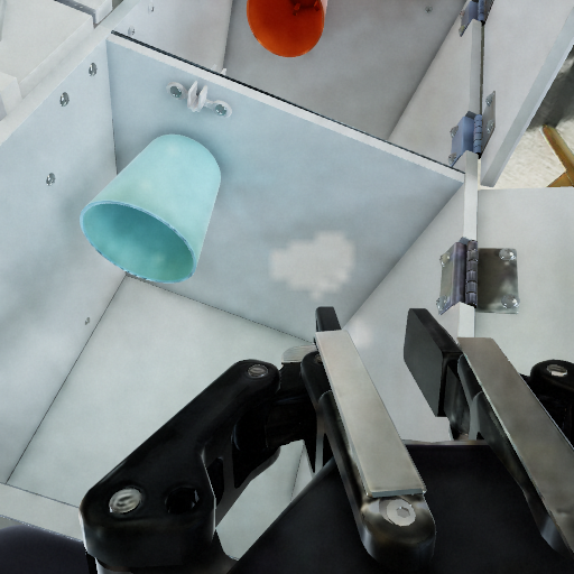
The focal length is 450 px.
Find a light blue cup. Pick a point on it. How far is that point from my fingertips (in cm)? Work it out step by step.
Where the fingertips would meet: pixel (370, 330), depth: about 17.1 cm
Light blue cup: pixel (174, 198), depth: about 27.4 cm
Ahead = object depth - fingertip depth = 27.4 - 17.1 = 10.3 cm
Right of the fingertips: about -9.9 cm
Down from the fingertips: about -7.0 cm
Total distance = sqrt(ahead^2 + right^2 + down^2) = sqrt(10.3^2 + (-9.9)^2 + (-7.0)^2) = 15.9 cm
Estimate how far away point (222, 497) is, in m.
0.10
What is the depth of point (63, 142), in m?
0.27
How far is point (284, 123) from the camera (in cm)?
28.8
